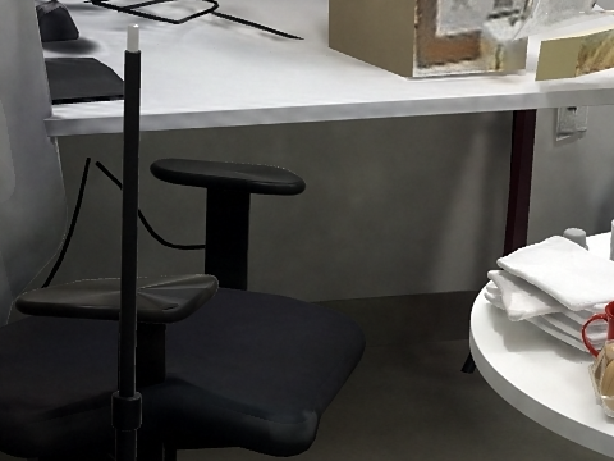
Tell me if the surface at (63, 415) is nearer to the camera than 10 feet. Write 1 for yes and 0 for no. 0
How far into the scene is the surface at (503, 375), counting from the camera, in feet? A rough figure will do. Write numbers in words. twelve feet
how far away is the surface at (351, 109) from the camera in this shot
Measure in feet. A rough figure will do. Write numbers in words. fifteen feet
